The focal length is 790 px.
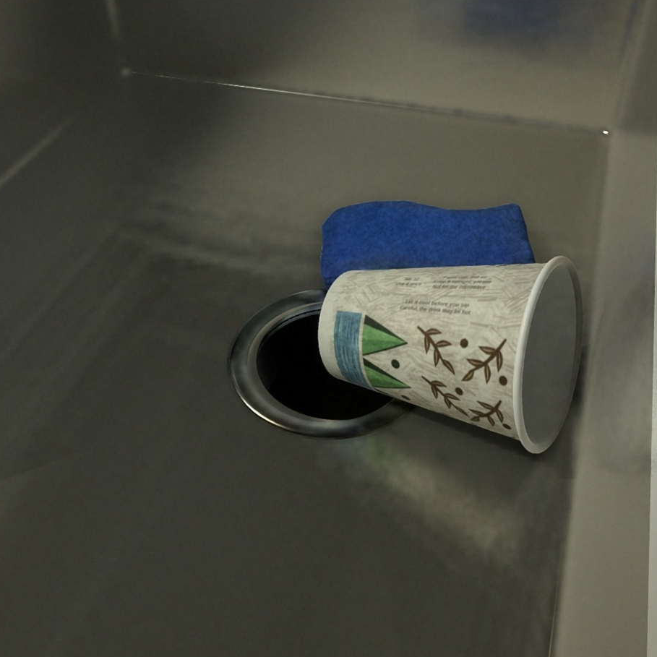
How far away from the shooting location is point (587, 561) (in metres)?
0.276

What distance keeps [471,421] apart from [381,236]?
0.503ft

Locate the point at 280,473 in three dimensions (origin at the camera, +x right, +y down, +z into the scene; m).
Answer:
(-0.024, 0.070, 0.381)

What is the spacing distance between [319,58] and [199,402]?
340mm

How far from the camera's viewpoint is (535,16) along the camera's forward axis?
0.561 meters

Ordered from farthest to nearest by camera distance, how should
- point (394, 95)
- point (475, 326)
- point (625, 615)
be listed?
point (394, 95) > point (475, 326) > point (625, 615)

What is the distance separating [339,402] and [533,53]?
30.7 cm

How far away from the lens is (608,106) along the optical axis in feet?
1.927

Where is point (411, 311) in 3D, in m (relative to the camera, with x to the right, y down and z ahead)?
(0.039, -0.008, 0.371)

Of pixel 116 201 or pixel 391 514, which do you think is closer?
pixel 391 514

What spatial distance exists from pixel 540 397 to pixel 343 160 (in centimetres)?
26.2

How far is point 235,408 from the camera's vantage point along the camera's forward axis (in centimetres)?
41.3

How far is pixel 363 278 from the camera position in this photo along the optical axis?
0.403m

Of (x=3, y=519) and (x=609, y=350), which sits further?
(x=3, y=519)

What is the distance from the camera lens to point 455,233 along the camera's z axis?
479mm

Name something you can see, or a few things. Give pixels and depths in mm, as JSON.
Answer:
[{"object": "coffee cup", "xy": [415, 332], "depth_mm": 367}]

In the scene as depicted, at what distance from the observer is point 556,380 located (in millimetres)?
404

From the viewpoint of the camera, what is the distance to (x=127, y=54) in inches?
26.87
